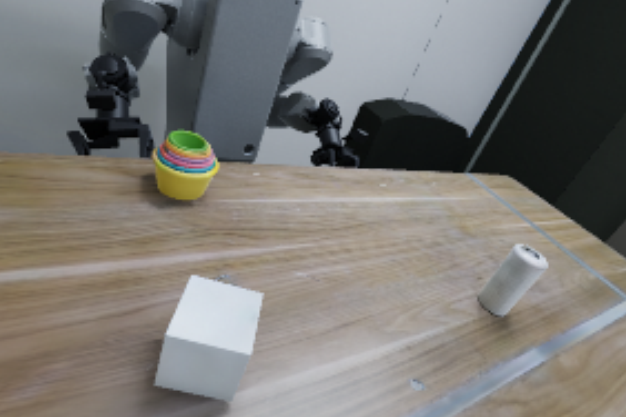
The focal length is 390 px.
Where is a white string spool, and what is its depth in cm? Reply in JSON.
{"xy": [507, 293], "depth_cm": 54.5}
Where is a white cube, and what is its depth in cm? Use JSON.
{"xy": [227, 318], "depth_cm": 31.8}
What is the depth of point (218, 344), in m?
0.296
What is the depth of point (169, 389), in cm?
32.2
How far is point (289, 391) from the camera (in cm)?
35.7
